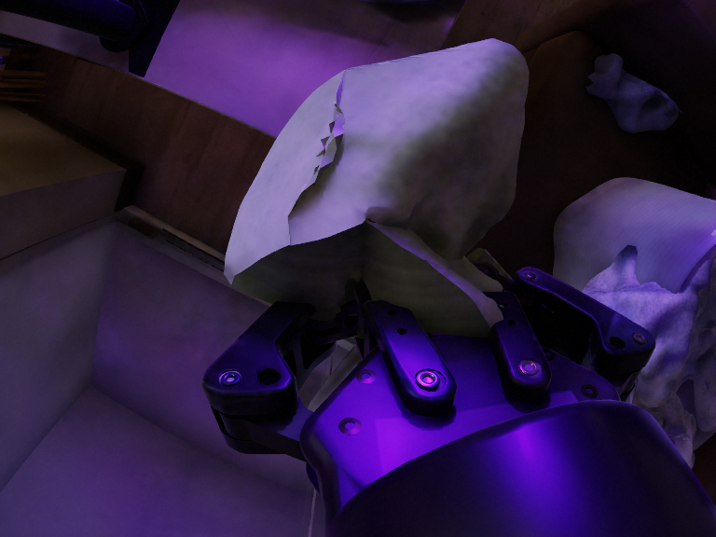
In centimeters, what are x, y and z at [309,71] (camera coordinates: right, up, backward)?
(-3.8, 15.2, -25.6)

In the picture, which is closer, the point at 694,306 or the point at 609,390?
the point at 609,390

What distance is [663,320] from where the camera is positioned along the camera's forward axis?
0.860 feet

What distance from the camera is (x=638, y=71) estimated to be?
46.6cm

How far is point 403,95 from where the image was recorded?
97 millimetres

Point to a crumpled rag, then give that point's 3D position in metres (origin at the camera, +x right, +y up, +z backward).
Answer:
[611,82], at (0.410, 0.301, -0.445)

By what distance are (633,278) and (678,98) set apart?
43.3 cm

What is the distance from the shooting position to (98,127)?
0.929 metres

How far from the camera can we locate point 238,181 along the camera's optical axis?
3.287 ft

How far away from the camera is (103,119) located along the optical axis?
922 millimetres

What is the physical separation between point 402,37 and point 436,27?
1.18 inches

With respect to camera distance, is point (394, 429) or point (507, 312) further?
point (507, 312)

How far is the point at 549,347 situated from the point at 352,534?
107 millimetres

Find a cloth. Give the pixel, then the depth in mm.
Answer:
[367,149], 96 mm

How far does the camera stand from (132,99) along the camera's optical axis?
0.908 m

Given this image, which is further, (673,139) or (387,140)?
(673,139)

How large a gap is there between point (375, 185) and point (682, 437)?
0.520 meters

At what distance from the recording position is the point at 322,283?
10.7 cm

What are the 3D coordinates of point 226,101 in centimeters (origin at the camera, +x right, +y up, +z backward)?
(-10.5, 13.4, -26.1)
